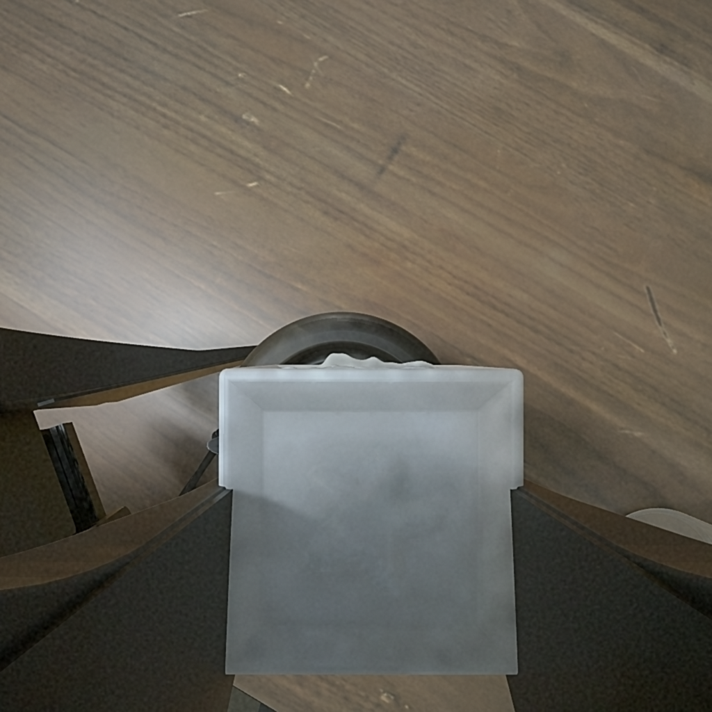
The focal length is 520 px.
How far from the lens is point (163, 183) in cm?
26.9

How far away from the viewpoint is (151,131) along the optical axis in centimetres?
27.0

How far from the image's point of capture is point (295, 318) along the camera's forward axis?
0.268 meters

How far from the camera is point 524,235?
27.2 cm

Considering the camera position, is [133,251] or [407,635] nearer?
[407,635]

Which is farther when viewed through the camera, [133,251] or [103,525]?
[133,251]

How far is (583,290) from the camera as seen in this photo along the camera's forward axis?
0.272 meters

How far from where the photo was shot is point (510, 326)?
270 mm

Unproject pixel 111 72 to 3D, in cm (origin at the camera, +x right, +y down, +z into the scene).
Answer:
(-12.8, -14.9, 27.1)

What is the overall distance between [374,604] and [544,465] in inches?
7.97

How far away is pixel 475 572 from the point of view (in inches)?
3.53

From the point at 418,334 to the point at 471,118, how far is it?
0.387ft

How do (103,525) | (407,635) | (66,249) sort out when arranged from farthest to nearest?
(66,249) > (407,635) > (103,525)

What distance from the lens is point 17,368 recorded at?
0.131 m

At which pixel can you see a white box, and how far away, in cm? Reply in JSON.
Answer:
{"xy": [420, 493], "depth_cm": 9.0}

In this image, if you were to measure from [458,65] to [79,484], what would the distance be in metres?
0.270

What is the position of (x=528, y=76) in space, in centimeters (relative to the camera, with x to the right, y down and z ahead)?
(9.2, -14.9, 27.5)

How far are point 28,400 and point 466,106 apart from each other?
247 mm
